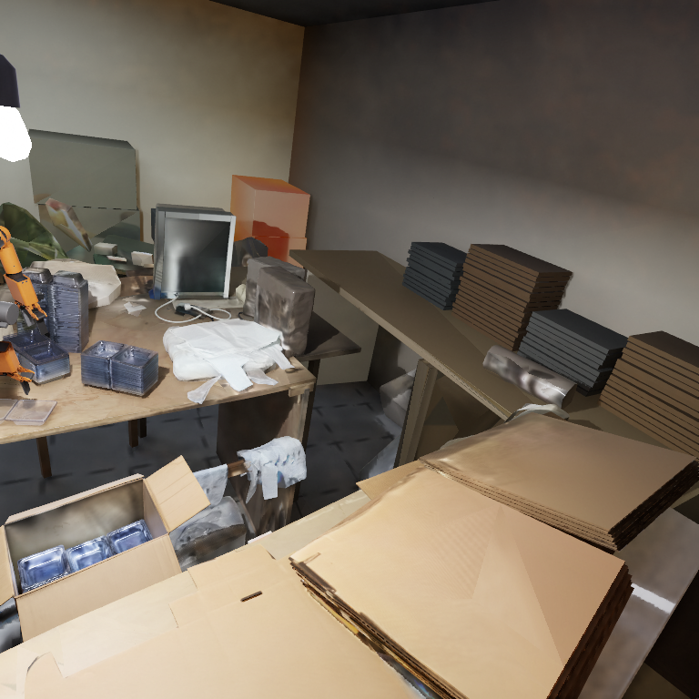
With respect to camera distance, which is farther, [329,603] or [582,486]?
[582,486]

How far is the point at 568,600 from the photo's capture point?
0.774 m

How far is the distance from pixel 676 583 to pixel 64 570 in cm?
151.8

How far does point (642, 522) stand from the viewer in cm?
100.6

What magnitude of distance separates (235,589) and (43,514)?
27.09 inches

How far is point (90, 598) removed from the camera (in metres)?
1.072

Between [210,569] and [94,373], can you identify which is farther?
[94,373]

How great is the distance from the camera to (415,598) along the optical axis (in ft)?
2.554

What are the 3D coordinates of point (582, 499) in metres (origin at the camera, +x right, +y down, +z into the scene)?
(0.500, 0.322, 1.016)

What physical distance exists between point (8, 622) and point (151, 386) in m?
1.099

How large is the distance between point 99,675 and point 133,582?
1.446ft

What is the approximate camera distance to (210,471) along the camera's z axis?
173.3cm

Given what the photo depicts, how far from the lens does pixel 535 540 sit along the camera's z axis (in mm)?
900

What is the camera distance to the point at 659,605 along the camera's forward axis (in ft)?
3.407

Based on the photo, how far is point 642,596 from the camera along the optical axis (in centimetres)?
105.2

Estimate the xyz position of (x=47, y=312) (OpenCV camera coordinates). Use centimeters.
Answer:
(-106.7, -13.0, 167.1)

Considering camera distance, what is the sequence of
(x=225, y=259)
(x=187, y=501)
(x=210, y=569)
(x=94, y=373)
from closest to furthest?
(x=210, y=569), (x=187, y=501), (x=94, y=373), (x=225, y=259)

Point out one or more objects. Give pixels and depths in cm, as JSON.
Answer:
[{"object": "screen", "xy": [204, 268], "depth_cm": 232.5}]
